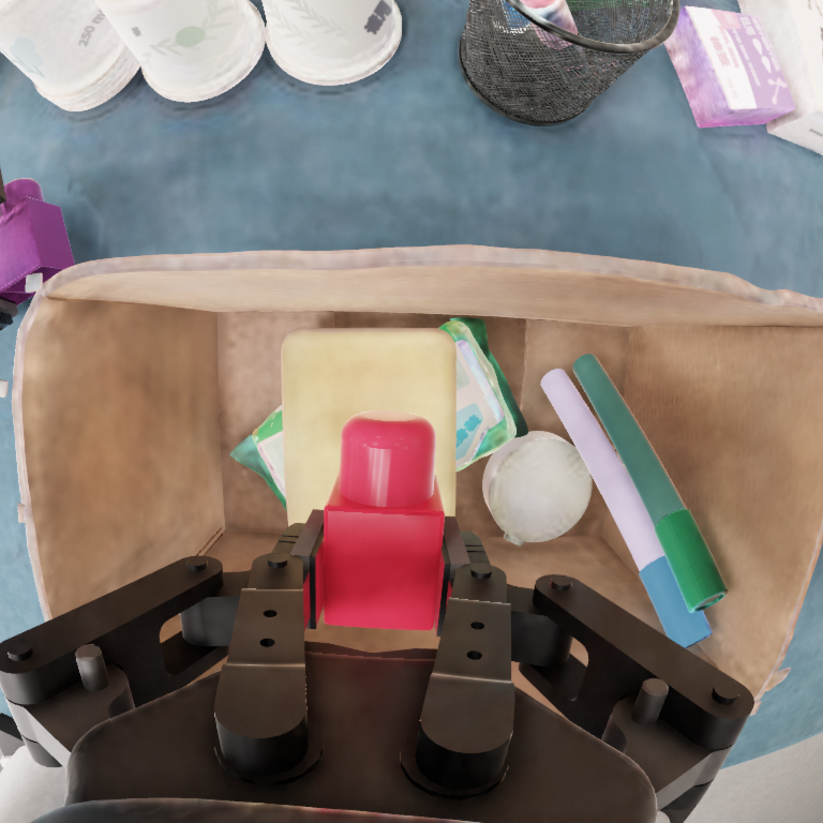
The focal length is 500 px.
> Give the horizontal offset in the image from the fingertips to the purple small box at (x=745, y=83). (Unit: cm) Return JSON. Positive means right.
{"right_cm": 20.6}
> Pick whichever of the black pen cup at (x=544, y=98) and the marker at (x=574, y=414) is closer to the fingertips. Return JSON.
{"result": "marker"}
> What forward advance puts the fingertips level with the purple small box at (x=745, y=83)? (Unit: cm) Return JSON.
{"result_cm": 7.9}
